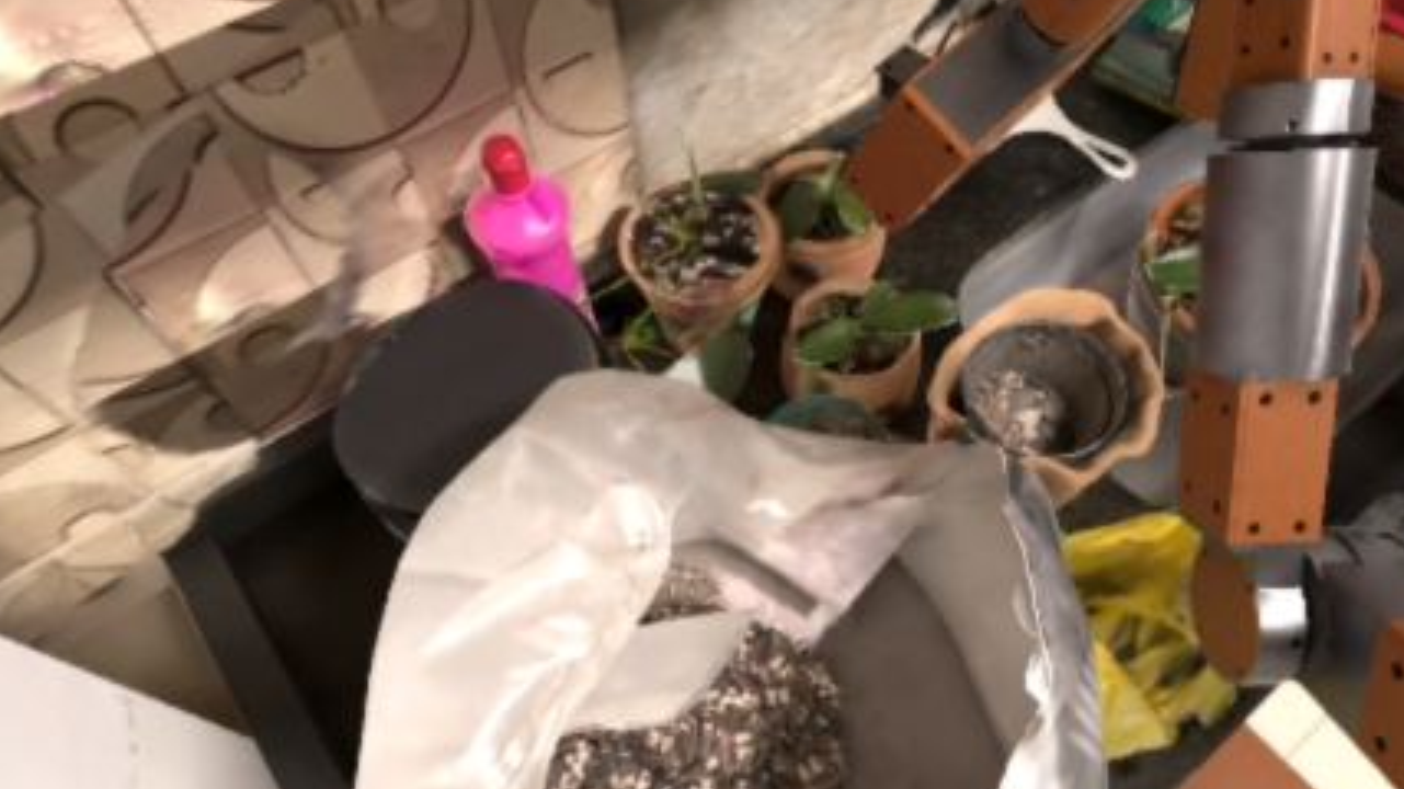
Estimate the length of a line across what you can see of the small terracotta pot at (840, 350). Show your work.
Real size: about 10.3 cm
Opposite edges: (786, 325), (920, 359)
Apparent size = sqrt((920 - 786)^2 + (359 - 325)^2) = 138 px
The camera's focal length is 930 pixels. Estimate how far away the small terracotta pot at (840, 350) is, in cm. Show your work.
Distance from the camera = focal length * real size / apparent size = 930 * 10.3 / 138 = 69.4 cm
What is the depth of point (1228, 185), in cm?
35.1
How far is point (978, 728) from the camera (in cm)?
49.7
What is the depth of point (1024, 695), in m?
0.434
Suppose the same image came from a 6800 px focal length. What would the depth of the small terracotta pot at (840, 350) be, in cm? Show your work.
Distance from the camera = focal length * real size / apparent size = 6800 * 10.3 / 138 = 507.5 cm
